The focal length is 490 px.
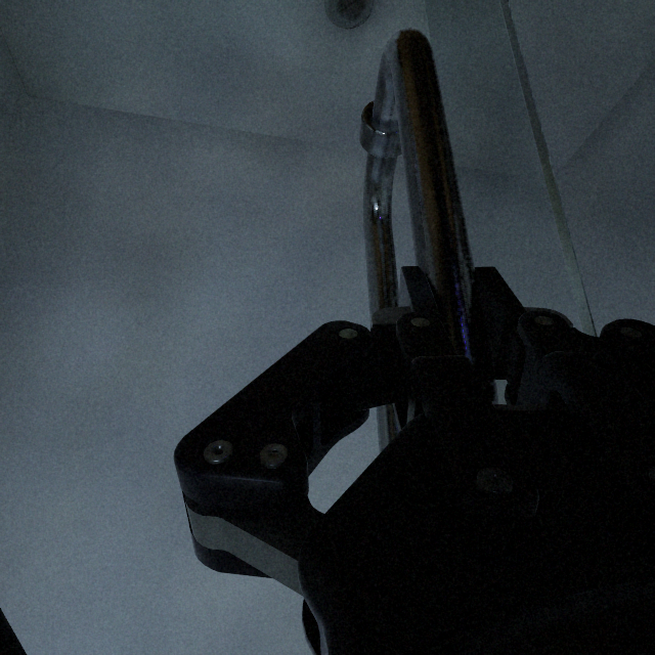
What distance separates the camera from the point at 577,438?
0.09 m

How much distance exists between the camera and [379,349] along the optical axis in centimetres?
12.4

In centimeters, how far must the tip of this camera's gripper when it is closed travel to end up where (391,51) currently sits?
11.6

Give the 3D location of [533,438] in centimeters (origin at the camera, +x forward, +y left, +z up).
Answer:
(9.0, -3.8, -2.0)

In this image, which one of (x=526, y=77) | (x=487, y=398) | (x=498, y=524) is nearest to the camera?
(x=498, y=524)

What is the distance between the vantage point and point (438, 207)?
164 millimetres

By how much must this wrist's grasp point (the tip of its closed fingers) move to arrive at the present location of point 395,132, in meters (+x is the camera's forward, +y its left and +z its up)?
(0.095, 0.004, 0.093)

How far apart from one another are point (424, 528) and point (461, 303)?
0.09m

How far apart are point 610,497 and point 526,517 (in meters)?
0.02

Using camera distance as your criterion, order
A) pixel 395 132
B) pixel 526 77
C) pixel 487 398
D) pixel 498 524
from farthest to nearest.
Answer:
1. pixel 526 77
2. pixel 395 132
3. pixel 487 398
4. pixel 498 524

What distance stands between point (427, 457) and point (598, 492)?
27mm

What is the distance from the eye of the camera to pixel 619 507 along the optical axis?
0.250 ft

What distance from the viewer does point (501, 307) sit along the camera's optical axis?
137 millimetres

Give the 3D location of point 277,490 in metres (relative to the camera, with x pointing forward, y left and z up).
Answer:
(0.080, 0.008, -0.027)

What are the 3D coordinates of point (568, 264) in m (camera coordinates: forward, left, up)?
(0.234, -0.116, 0.030)

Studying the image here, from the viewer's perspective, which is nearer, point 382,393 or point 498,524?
point 498,524

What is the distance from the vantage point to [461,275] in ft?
0.50

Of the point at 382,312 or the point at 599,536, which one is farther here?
the point at 382,312

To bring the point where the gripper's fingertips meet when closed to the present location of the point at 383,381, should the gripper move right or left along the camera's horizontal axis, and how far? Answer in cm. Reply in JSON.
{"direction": "left", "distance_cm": 2.6}

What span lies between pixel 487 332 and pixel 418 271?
0.097 ft

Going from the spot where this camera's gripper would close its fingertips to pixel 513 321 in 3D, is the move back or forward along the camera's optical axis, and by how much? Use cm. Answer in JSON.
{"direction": "back", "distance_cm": 3.7}

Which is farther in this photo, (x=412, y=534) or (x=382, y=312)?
(x=382, y=312)

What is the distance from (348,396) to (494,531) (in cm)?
6.0

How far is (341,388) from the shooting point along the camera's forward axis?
123 mm

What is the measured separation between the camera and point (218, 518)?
8.4 centimetres

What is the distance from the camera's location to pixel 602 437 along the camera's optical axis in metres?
0.08
